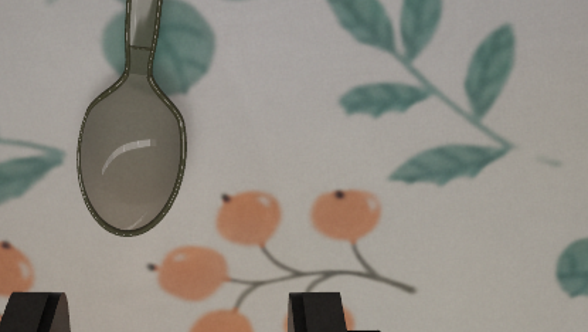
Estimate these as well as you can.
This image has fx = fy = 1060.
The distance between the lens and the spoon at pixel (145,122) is 30 cm.
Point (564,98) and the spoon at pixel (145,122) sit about 12 cm from each other.
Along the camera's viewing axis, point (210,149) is 31 cm out.
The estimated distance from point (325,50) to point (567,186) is 9 cm.
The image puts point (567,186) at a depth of 32 cm.
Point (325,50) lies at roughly 29 cm from the camera.
